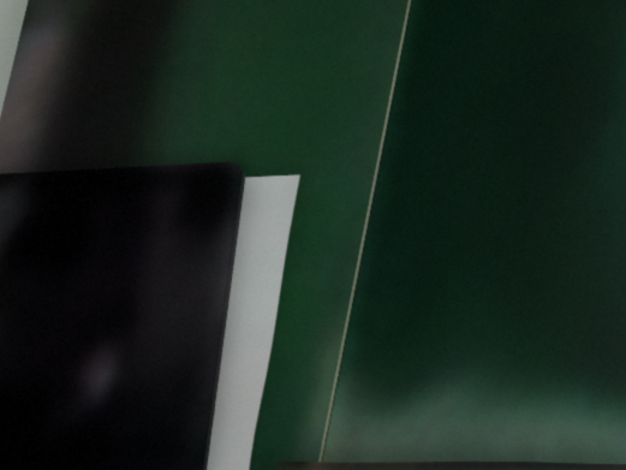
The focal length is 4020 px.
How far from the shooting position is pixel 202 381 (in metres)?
1.73

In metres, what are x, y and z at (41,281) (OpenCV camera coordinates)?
(-0.120, 0.021, 1.774)

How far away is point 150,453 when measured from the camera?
67.77 inches

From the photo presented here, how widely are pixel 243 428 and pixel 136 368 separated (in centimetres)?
5.7

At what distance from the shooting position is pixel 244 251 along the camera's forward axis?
5.775 feet

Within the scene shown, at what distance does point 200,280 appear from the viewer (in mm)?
1753

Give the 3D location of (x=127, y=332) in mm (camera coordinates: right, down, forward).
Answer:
(-81, 42, 1751)

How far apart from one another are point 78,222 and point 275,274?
0.315 ft

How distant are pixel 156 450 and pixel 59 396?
0.05 meters

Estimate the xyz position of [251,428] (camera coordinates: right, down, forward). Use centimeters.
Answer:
(-2.6, 8.3, 172.0)

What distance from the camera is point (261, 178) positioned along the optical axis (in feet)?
5.82

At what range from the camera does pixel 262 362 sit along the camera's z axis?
173.4cm

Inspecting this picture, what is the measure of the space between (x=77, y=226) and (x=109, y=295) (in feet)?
0.13

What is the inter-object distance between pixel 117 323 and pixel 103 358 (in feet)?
0.06

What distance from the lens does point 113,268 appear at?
5.798 feet

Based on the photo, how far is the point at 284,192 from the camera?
176.8cm

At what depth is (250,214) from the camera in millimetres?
1768
